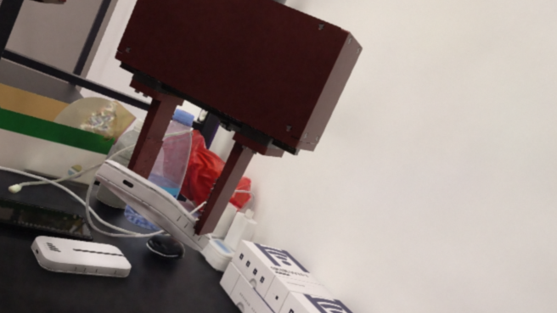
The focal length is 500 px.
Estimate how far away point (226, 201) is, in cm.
37.3
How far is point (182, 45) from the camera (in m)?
0.358
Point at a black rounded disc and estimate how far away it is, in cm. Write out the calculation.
Location: (159, 243)
Opposite edges: (149, 239), (184, 256)
Apparent size = sqrt((184 - 149)^2 + (256 - 239)^2) = 39 px
Real size ≈ 5.5 cm
Depth = focal length * real size / apparent size = 500 * 5.5 / 39 = 70.5 cm
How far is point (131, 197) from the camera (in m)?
0.322
